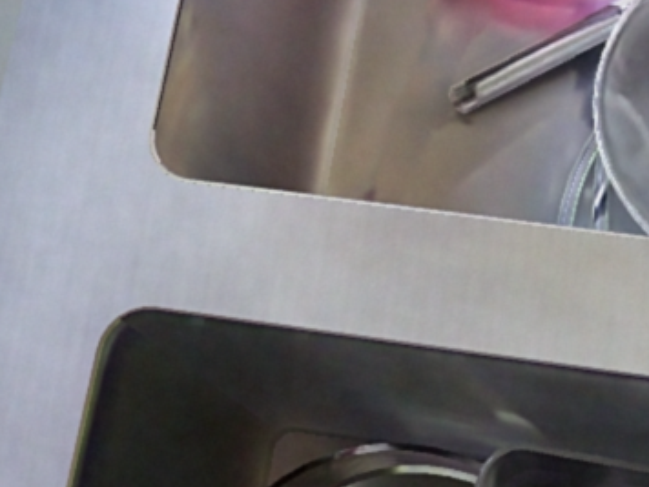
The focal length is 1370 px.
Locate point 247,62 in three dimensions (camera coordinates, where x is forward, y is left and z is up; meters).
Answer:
(0.755, 0.042, 0.098)

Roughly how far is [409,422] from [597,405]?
16.5 centimetres

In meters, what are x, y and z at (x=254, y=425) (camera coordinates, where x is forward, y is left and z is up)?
(0.843, 0.043, -0.111)

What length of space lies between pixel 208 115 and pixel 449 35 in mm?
285

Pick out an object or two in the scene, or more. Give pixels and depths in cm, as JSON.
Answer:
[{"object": "metal whisk", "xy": [462, 99], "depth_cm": 90.8}]

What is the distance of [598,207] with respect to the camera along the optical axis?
34.63 inches

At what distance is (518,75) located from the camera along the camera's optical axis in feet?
2.97

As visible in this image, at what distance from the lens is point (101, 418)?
629mm

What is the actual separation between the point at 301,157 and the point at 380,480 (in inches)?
8.77

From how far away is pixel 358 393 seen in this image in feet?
2.38

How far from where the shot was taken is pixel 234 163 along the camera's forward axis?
75.4 centimetres

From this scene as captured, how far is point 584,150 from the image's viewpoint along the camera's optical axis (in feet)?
2.93

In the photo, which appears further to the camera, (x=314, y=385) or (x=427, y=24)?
(x=427, y=24)

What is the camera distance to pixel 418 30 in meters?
0.95

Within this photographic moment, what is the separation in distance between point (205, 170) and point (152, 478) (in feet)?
0.52

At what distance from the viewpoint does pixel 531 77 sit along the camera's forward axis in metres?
0.91
